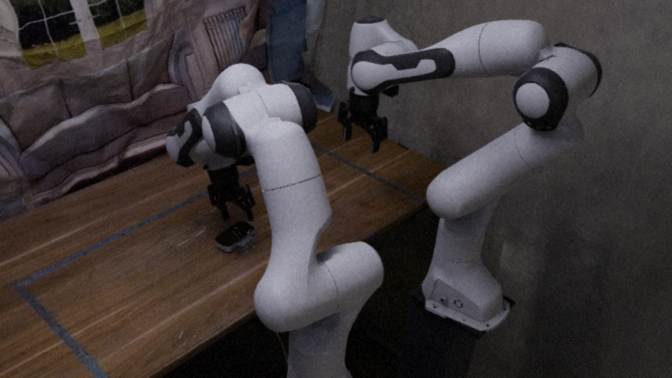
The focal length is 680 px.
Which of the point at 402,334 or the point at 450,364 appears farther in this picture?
the point at 402,334

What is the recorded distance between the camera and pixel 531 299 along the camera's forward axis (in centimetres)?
220.3

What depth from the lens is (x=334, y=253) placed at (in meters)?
1.23

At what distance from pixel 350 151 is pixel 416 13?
499 millimetres

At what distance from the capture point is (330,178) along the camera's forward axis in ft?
7.07

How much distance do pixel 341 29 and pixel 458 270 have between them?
1095 mm

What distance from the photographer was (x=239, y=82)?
1294 mm

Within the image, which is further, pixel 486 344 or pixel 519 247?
pixel 486 344

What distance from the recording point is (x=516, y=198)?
210.3 centimetres

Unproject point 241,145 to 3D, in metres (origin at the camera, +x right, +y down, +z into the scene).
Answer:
(-0.169, -0.077, 1.216)

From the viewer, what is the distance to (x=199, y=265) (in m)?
1.77

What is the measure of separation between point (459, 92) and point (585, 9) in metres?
0.48

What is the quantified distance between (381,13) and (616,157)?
86.9 cm

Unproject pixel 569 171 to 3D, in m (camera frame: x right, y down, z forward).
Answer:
(0.662, -0.048, 1.941)

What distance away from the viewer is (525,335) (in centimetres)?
227.6

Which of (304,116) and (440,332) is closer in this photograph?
(304,116)

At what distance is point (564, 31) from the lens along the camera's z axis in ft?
5.91
